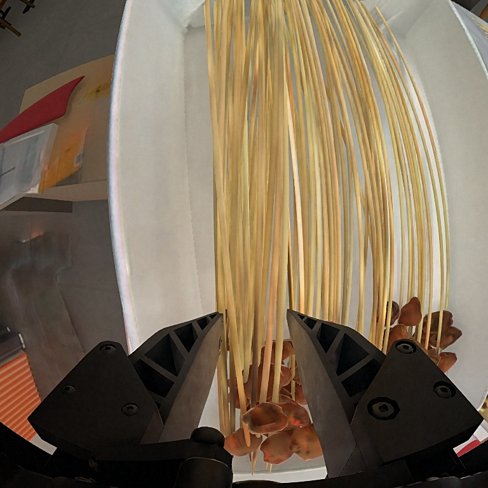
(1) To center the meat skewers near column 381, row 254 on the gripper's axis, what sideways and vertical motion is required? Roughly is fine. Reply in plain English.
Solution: To line the gripper up with the meat skewers near column 381, row 254 in its own frame, it should move 8 centimeters to the right and 2 centimeters up.
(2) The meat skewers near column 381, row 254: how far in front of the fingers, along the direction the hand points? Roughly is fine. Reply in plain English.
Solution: The meat skewers near column 381, row 254 lie ahead of the gripper tips, along the gripper axis, by 3 centimeters.
